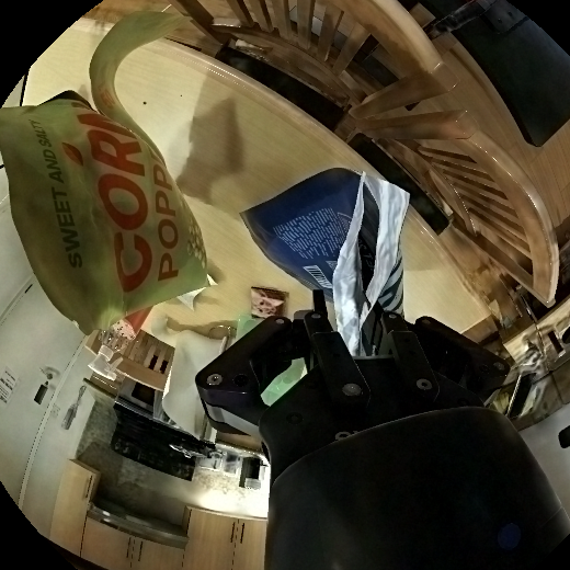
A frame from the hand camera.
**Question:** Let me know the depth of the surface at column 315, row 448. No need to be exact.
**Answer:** 0.06 m.

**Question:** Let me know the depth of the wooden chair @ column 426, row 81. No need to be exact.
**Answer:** 0.17 m.

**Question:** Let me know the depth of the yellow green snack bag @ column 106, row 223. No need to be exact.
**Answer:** 0.11 m.

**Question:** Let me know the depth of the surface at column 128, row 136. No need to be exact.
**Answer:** 0.14 m.

